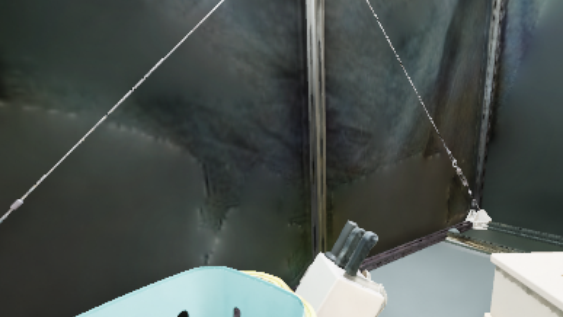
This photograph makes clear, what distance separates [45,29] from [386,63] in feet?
1.772

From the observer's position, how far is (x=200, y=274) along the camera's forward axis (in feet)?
1.187

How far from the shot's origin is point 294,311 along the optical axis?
0.938 ft

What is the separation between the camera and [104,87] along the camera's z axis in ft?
1.185

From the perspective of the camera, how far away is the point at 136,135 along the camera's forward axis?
380 mm

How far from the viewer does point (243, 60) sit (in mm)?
452

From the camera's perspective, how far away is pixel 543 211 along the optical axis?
746mm

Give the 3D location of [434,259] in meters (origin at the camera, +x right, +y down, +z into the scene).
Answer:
(0.347, 0.233, 0.638)

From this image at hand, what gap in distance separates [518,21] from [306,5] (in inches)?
24.58

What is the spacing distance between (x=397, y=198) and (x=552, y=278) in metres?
0.342

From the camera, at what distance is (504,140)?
0.800 metres

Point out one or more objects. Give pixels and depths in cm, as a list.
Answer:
- dark utensil handle (352, 272): 31.5 cm

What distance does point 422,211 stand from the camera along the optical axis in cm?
72.8

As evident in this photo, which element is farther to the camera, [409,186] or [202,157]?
[409,186]

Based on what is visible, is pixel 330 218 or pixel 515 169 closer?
pixel 330 218

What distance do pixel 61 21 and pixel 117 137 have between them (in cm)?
12.8

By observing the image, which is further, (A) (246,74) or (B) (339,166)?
(B) (339,166)

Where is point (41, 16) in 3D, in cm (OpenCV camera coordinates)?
(-24.6, -14.1, 33.1)
